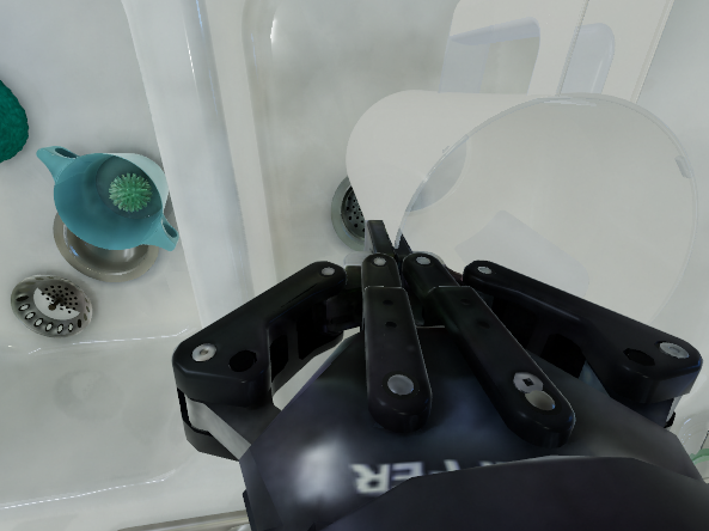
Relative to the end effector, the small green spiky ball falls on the left.
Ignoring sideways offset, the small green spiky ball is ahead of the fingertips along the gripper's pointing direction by 20.2 cm.
